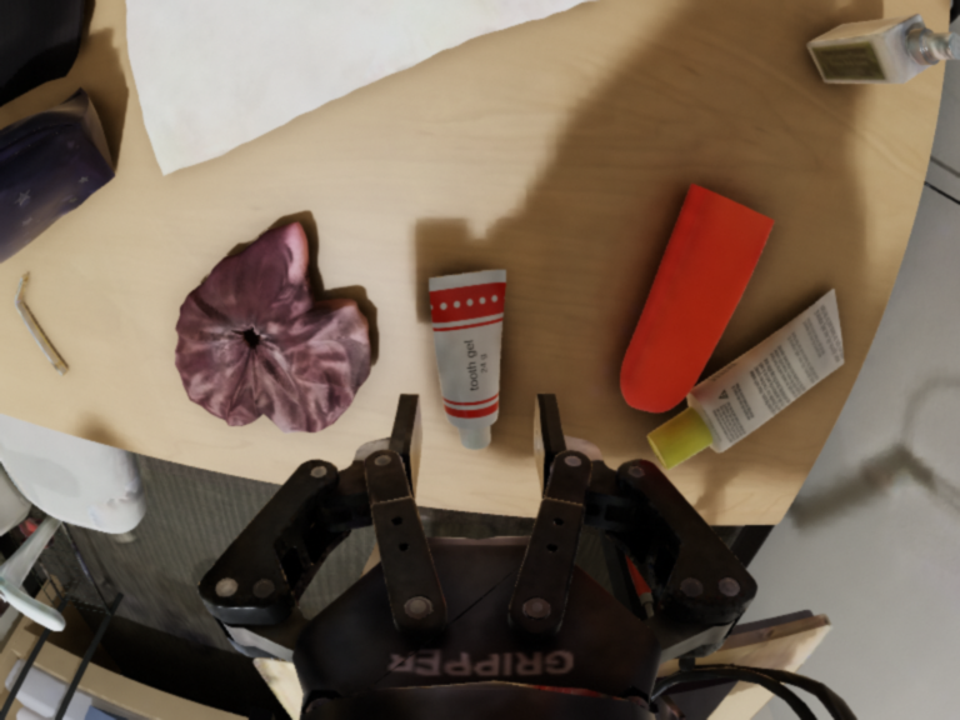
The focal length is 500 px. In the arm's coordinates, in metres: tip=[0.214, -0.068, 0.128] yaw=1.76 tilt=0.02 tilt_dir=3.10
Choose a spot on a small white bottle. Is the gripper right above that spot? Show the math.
Small white bottle: pixel (855, 63)
Where the gripper would land: (478, 377)
Error right in the image: about 0.155 m
Error up in the image: about 0.154 m
Image right, in the arm's axes = (cos(yaw), sin(yaw)) = (cos(1.76), sin(1.76)) = (-0.188, 0.982)
Image up, in the arm's axes = (-sin(yaw), cos(yaw)) = (-0.982, -0.188)
Move = error right * image right + error up * image up = 0.155 * (-0.188, 0.982) + 0.154 * (-0.982, -0.188) = (-0.180, 0.123) m
Target = tip + move = (0.214, -0.068) + (-0.180, 0.123) = (0.034, 0.055) m
Distance to move = sqrt((-0.180)^2 + 0.123^2) = 0.218 m
Lined up (within 0.02 m)? 0.218 >= 0.02, so no
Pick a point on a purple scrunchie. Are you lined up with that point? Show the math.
Purple scrunchie: pixel (271, 375)
Where the gripper would land: (478, 377)
Error right in the image: about -0.097 m
Error up in the image: about -0.001 m
Image right, in the arm's axes = (cos(yaw), sin(yaw)) = (cos(1.76), sin(1.76)) = (-0.188, 0.982)
Image up, in the arm's axes = (-sin(yaw), cos(yaw)) = (-0.982, -0.188)
Move = error right * image right + error up * image up = -0.097 * (-0.188, 0.982) + (-0.001) * (-0.982, -0.188) = (0.019, -0.095) m
Target = tip + move = (0.214, -0.068) + (0.019, -0.095) = (0.233, -0.163) m
Distance to move = sqrt(0.019^2 + (-0.095)^2) = 0.097 m
Lined up (within 0.02 m)? 0.097 >= 0.02, so no
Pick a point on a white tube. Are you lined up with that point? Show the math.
White tube: pixel (756, 374)
Where the gripper would land: (478, 377)
Error right in the image: about 0.134 m
Error up in the image: about 0.003 m
Image right, in the arm's axes = (cos(yaw), sin(yaw)) = (cos(1.76), sin(1.76)) = (-0.188, 0.982)
Image up, in the arm's axes = (-sin(yaw), cos(yaw)) = (-0.982, -0.188)
Move = error right * image right + error up * image up = 0.134 * (-0.188, 0.982) + 0.003 * (-0.982, -0.188) = (-0.028, 0.131) m
Target = tip + move = (0.214, -0.068) + (-0.028, 0.131) = (0.186, 0.063) m
Distance to move = sqrt((-0.028)^2 + 0.131^2) = 0.134 m
Lined up (within 0.02 m)? 0.134 >= 0.02, so no
